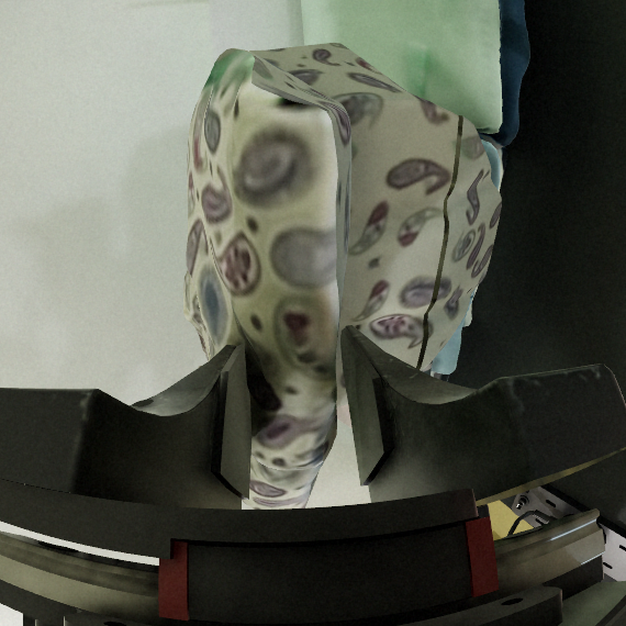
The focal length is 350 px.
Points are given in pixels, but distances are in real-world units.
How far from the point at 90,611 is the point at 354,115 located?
14.3 cm

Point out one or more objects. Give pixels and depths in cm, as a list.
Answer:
- paisley shirt (308, 148): 7.0 cm

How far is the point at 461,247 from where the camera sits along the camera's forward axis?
7.00 inches

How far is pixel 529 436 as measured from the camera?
0.100 ft

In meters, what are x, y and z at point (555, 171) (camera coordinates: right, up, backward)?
(0.194, 0.113, -0.222)

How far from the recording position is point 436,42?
187mm

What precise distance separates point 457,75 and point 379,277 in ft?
0.502

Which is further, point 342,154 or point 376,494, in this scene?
point 376,494

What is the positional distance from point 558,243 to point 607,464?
21.7 cm

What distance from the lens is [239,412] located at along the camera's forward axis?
4.22 inches

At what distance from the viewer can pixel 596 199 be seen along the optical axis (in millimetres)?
200

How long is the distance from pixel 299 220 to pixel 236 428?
0.206 ft

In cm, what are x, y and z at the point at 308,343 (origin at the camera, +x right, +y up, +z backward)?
(-0.1, -0.9, -10.0)

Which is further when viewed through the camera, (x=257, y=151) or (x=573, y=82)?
(x=573, y=82)

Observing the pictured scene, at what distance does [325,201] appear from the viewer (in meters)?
0.076

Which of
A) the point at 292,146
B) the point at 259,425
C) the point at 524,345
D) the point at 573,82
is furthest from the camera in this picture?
the point at 524,345

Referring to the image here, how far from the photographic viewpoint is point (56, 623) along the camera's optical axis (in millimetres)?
21

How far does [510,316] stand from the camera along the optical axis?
308 millimetres
